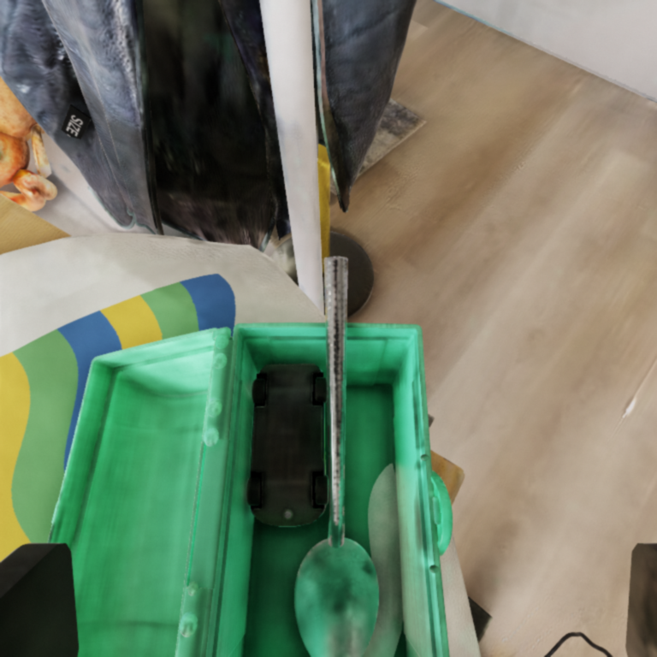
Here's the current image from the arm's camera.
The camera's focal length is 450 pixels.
Question: What distance separates the spoon seen at (328, 601) from the camera? Use a full sentence.
Answer: The image puts the spoon seen at (328, 601) at a depth of 18.4 centimeters.

Question: From this vantage point, how far off is the surface at (97, 375)? Use a full sentence.
Answer: The image puts the surface at (97, 375) at a depth of 20.8 centimeters.

Question: Say whether the surface at (390, 233) sits closer to the lens than the surface at (316, 546) does.
Answer: nope

Question: Give me the depth of the toy car seen at (300, 413). Use a full sentence.
Answer: The range from the camera to the toy car seen at (300, 413) is 19.2 centimeters.

Question: Tell me the distance between the camera and the surface at (390, 121). Use a full sentence.
Answer: From the viewpoint of this photo, the surface at (390, 121) is 162.7 centimeters away.

